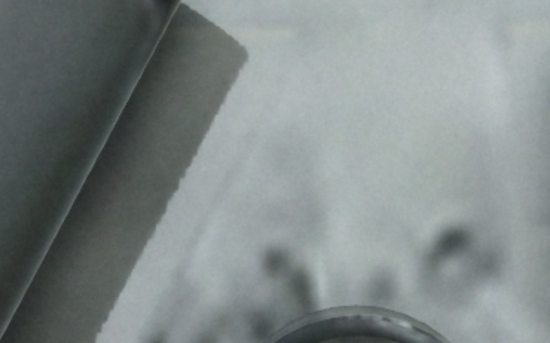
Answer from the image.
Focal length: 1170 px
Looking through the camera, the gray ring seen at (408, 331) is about 11.7 centimeters away.
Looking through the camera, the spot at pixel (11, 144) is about 10.4 centimeters away.
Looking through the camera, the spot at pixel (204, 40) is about 12.6 centimeters away.
